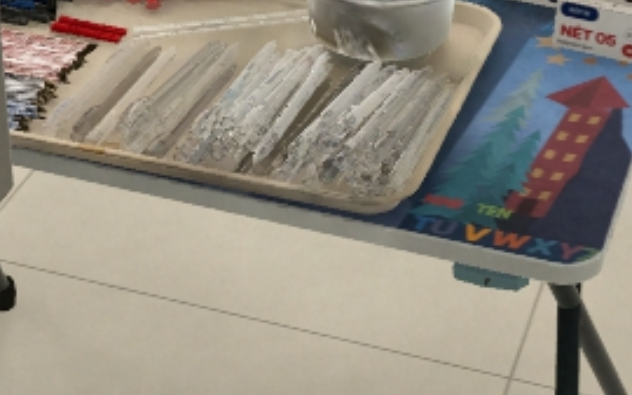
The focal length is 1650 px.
Input: Depth of the beige plastic tray seen at <478, 22> from the viewer?
a. 120.7 cm
b. 80.6 cm
c. 180.8 cm
Output: a. 120.7 cm
Input: Which is nearer to us in this shot, point <605, 22> or the clear pen barrel seen at <371, 160>?
a. point <605, 22>
b. the clear pen barrel seen at <371, 160>
Output: b. the clear pen barrel seen at <371, 160>
Input: What distance separates the gray cup seen at <415, 26> from the camera?
a. 1176.9 cm
b. 112.2 cm
c. 245.6 cm
d. 537.6 cm
Output: b. 112.2 cm
Input: Is point <113, 155> at a shallower depth than point <256, 29>?
a. No
b. Yes
Output: b. Yes
Input: For this image, is point <605, 24> less than 200 cm away from the camera?
a. No
b. Yes
Output: b. Yes
